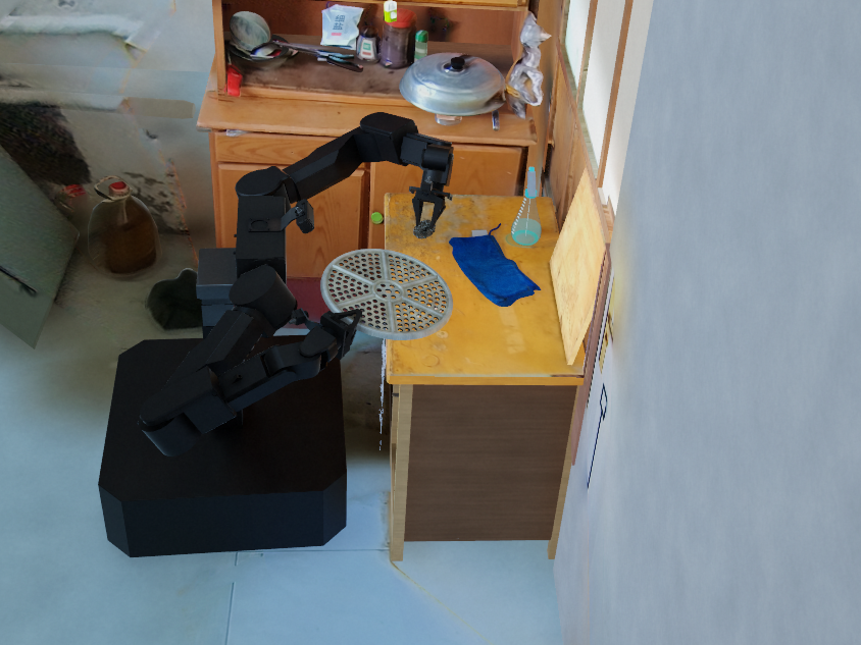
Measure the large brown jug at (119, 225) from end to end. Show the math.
Actual size ≈ 32.7 cm
Edge pixels: (110, 175), (129, 272)
Size in pixels = √((129 - 110)² + (272 - 175)²) = 99 px
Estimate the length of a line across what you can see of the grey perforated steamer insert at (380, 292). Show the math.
Actual size ≈ 30.6 cm
Edge pixels: (323, 273), (450, 315)
Size in pixels = √((450 - 323)² + (315 - 273)²) = 134 px
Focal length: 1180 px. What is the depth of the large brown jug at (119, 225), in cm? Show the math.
Distance from the camera = focal length × actual size / size in pixels = 1180 × 32.7 / 99 = 389.8 cm
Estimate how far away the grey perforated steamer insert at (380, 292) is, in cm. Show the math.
Distance from the camera = focal length × actual size / size in pixels = 1180 × 30.6 / 134 = 269.5 cm
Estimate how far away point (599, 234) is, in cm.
267.3
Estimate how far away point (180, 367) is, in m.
2.540
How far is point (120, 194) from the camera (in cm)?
381.5
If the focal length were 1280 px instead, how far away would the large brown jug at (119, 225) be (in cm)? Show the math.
Distance from the camera = focal length × actual size / size in pixels = 1280 × 32.7 / 99 = 422.8 cm
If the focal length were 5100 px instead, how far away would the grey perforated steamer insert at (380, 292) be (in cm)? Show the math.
Distance from the camera = focal length × actual size / size in pixels = 5100 × 30.6 / 134 = 1164.6 cm
